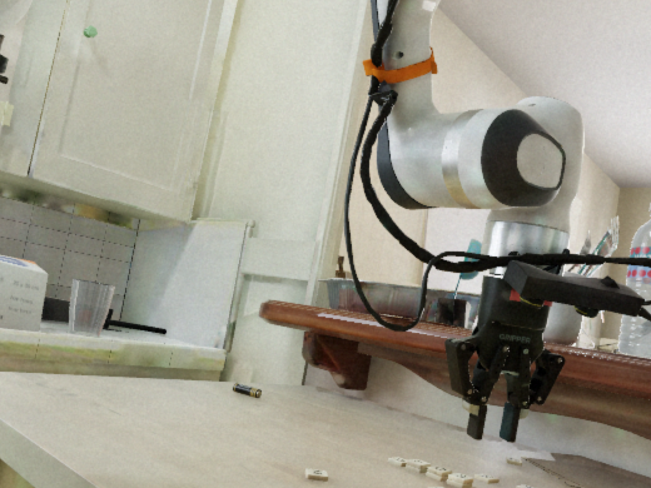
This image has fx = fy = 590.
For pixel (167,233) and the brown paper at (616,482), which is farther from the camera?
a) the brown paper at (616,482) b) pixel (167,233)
b) pixel (167,233)
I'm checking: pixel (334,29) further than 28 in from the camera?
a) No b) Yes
b) Yes
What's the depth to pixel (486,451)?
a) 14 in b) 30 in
b) 30 in
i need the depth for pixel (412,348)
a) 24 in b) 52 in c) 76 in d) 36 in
d) 36 in
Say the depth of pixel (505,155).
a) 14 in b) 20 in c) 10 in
b) 20 in
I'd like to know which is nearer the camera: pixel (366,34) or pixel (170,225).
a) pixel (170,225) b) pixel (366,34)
b) pixel (366,34)
